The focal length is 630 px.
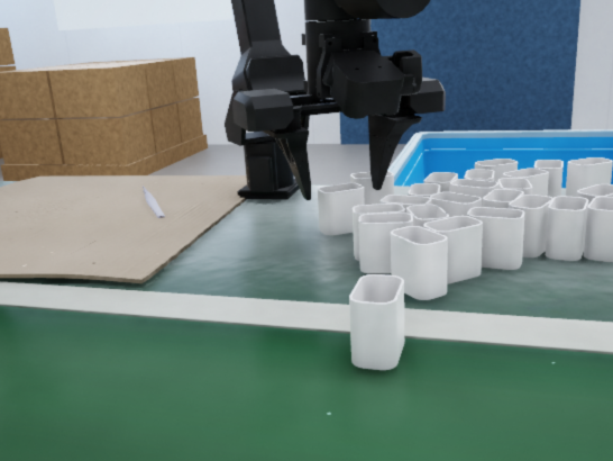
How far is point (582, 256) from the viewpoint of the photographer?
20.02 inches

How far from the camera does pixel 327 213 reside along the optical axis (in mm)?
590

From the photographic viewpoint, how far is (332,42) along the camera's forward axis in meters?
0.52

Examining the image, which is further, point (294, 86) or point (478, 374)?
point (294, 86)

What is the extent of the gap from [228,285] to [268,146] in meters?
0.26

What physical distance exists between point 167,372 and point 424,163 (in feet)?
3.58

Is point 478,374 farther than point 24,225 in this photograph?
No

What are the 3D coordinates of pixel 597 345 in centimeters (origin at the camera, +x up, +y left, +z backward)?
(-6.8, -17.2, -37.0)

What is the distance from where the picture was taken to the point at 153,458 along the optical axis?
0.30 metres

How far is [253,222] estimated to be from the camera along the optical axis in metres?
0.66

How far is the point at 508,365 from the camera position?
0.36 m

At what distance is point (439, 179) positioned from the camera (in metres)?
0.64

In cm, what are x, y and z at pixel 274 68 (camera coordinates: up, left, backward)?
(17.5, 3.4, -68.1)

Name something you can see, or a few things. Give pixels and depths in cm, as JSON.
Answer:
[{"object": "flat beige board", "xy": [95, 223], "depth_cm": 66.8}, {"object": "white plastic housing", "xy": [331, 197], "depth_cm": 58.4}, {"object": "long flat rail", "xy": [193, 308], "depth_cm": 45.3}]

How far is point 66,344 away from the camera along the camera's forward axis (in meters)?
0.41

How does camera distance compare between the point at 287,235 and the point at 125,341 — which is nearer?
the point at 125,341

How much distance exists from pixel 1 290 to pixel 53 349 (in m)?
0.13

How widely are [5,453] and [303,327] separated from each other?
0.613 ft
